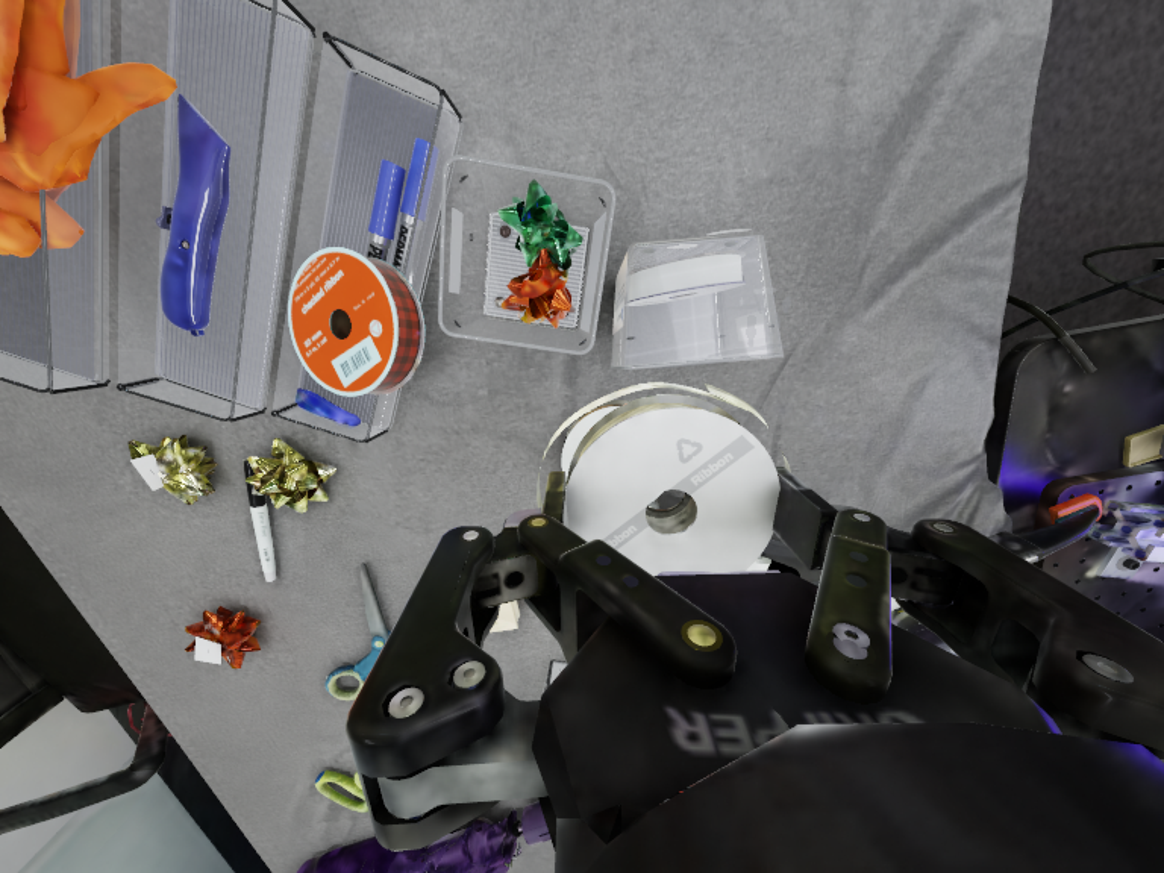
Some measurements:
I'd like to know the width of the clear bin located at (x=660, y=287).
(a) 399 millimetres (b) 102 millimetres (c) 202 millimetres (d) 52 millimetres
b
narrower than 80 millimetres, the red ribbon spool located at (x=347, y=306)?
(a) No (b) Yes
a
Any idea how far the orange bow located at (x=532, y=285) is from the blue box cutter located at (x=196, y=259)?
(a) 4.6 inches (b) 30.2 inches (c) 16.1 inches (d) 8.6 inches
d
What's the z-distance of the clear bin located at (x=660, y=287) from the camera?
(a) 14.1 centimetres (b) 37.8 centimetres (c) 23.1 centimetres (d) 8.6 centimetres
c
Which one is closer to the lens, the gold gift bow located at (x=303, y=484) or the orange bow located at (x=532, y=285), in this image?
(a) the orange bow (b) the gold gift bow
a
